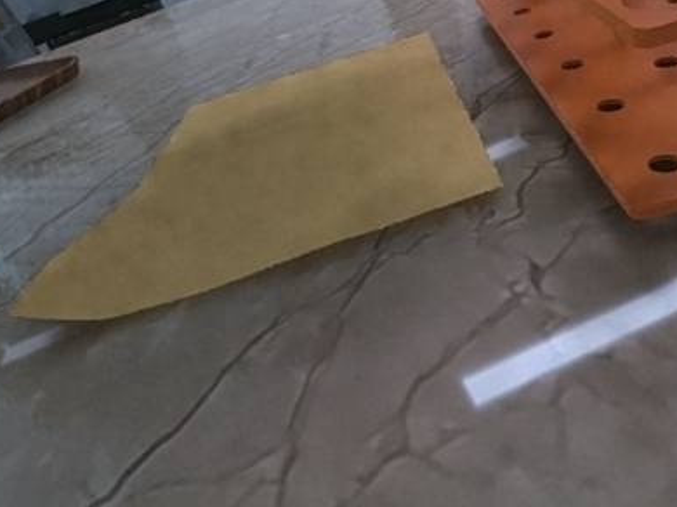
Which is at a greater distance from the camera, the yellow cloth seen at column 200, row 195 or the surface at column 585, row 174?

the yellow cloth seen at column 200, row 195

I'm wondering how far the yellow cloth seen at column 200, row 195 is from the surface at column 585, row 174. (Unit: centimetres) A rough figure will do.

15 cm

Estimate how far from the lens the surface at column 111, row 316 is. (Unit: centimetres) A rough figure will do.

16 cm

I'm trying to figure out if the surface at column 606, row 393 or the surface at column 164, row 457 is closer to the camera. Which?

the surface at column 606, row 393

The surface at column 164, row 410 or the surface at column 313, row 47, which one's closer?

the surface at column 164, row 410

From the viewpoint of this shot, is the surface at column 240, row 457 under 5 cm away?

no

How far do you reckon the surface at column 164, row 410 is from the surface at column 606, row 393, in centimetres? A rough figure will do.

10 cm

